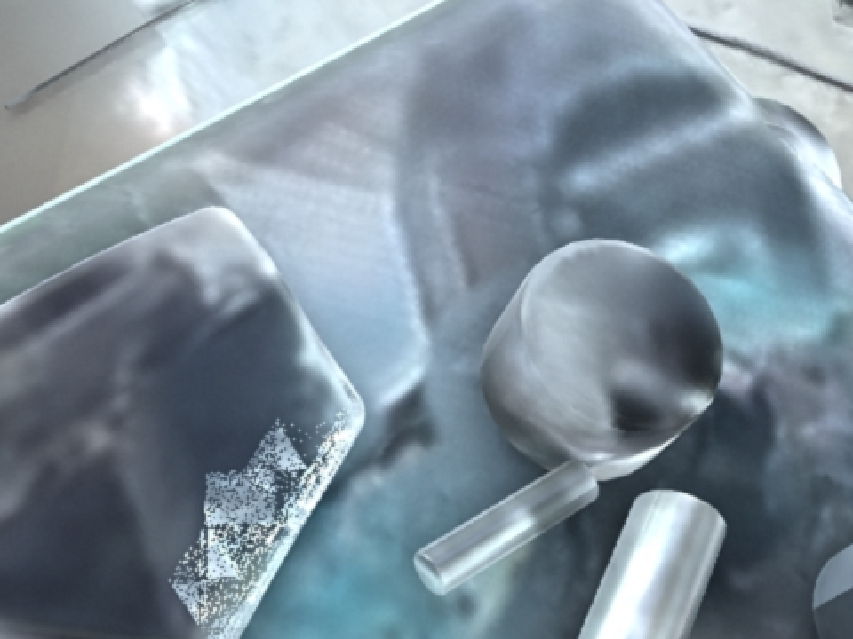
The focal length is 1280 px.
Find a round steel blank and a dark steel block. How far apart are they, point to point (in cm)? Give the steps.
Round steel blank: pixel (642, 341), depth ≈ 15.0 cm
Dark steel block: pixel (79, 478), depth ≈ 13.9 cm
Difference in the image plane ≈ 6.5 cm
Depth difference = 15.0 - 13.9 = 1.1 cm
Total distance = sqrt(difference in the image plane^2 + depth difference^2) = sqrt(6.5^2 + 1.1^2) = 6.6 cm
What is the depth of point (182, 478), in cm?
14.5
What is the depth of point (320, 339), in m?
0.158
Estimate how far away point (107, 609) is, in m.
0.137
